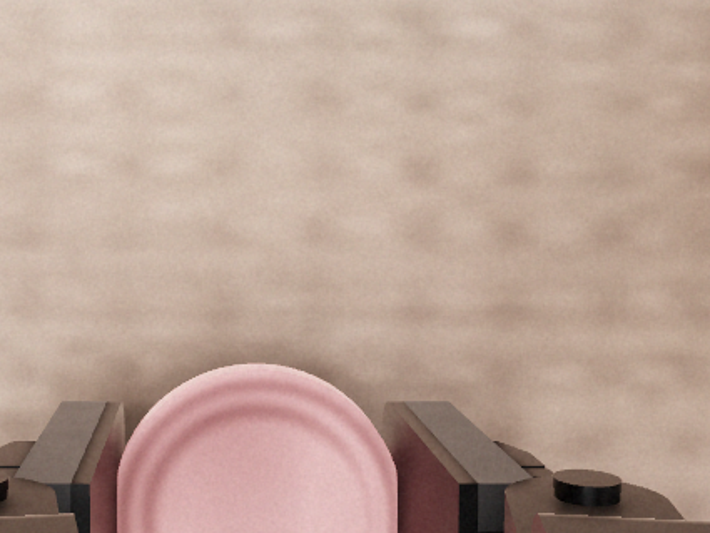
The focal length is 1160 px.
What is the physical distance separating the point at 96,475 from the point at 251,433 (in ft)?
0.084

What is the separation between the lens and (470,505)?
98mm

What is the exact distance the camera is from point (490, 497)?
98 millimetres

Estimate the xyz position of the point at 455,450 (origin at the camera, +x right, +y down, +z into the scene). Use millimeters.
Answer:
(9, 17, 109)

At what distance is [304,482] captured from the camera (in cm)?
12.2

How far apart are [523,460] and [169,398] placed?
0.037m

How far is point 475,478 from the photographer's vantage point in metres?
0.099

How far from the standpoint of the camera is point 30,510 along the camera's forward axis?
3.25 inches

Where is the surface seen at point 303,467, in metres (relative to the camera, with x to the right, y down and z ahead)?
(-0.006, 0.021, 0.122)

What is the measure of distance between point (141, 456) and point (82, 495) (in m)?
0.027

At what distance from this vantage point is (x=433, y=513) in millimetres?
108

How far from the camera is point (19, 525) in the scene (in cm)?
6.3

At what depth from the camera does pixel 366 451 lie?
124 millimetres

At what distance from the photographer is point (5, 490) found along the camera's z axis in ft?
0.278

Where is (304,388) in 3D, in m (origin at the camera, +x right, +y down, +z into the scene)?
(-0.005, 0.013, 0.123)
